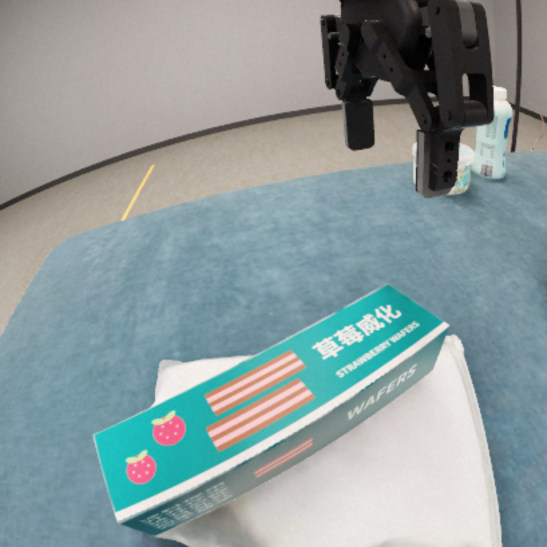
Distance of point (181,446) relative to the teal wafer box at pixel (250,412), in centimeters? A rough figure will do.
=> 4
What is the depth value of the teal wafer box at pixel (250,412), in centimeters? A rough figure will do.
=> 17
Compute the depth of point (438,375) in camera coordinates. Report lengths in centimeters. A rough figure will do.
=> 23
